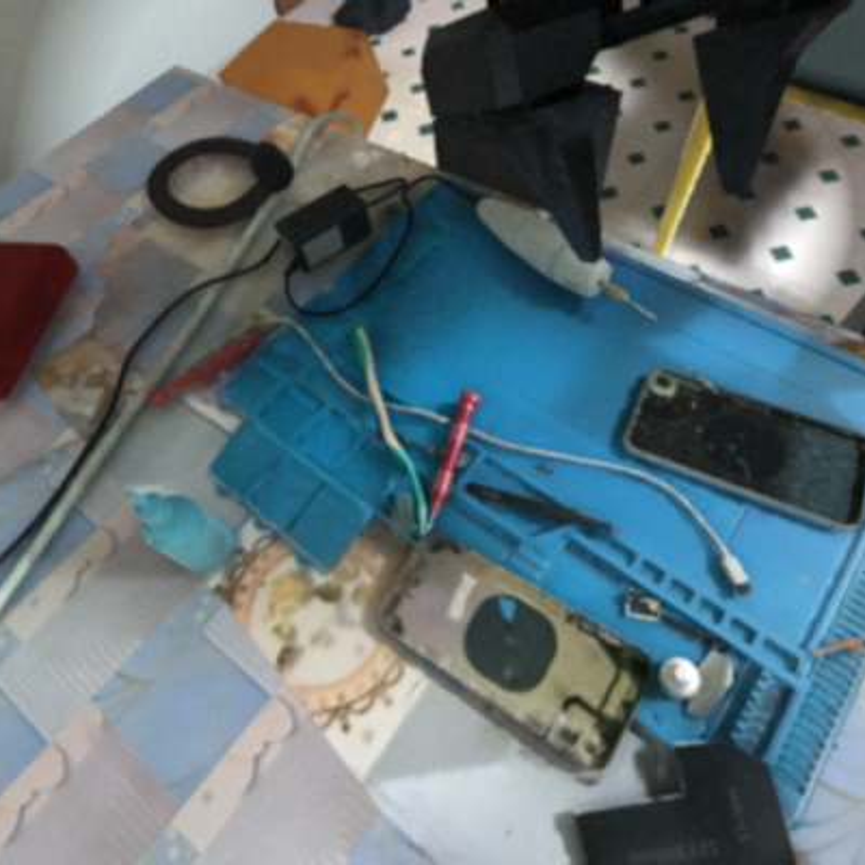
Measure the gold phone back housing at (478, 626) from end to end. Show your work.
Actual span ≈ 15.3 cm
Edge pixels: (396, 577), (631, 718)
Span in pixels = √((631 - 396)² + (718 - 577)²) = 274 px
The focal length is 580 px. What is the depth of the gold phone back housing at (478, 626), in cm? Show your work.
Depth = focal length × actual span / span in pixels = 580 × 15.3 / 274 = 32.4 cm
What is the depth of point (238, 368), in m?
0.45
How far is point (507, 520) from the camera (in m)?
0.38
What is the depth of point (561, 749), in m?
0.31
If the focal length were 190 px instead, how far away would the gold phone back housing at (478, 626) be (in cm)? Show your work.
Depth = focal length × actual span / span in pixels = 190 × 15.3 / 274 = 10.6 cm
